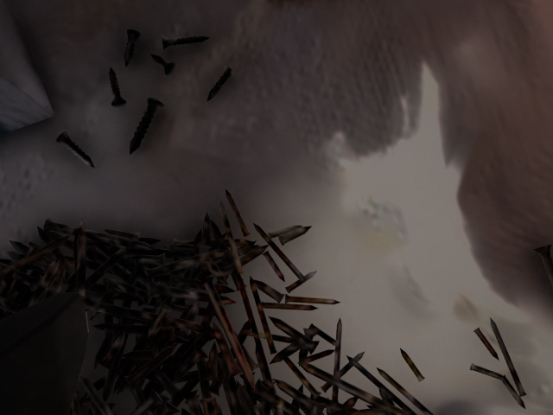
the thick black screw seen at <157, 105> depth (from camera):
21 cm
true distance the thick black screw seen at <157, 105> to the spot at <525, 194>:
13 cm
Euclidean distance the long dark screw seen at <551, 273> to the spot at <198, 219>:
12 cm
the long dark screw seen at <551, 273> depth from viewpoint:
20 cm
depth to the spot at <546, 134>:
22 cm
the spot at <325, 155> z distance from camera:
21 cm
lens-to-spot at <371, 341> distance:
20 cm
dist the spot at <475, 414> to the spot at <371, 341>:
4 cm
